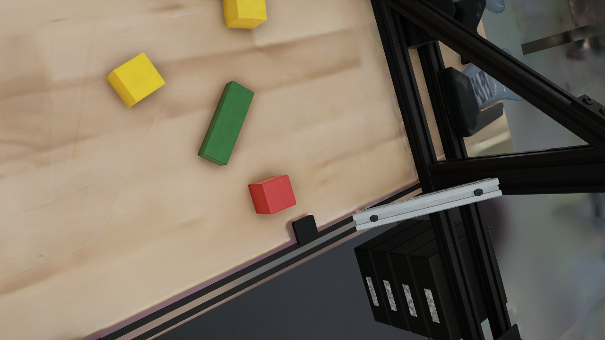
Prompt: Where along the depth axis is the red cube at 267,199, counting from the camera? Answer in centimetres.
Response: 44.8

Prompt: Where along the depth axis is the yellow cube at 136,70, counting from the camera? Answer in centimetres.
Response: 39.1

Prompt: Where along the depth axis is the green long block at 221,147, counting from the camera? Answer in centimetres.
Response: 44.2

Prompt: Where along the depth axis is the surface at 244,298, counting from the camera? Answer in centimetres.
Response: 143.3

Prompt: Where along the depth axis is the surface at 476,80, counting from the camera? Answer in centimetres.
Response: 64.0

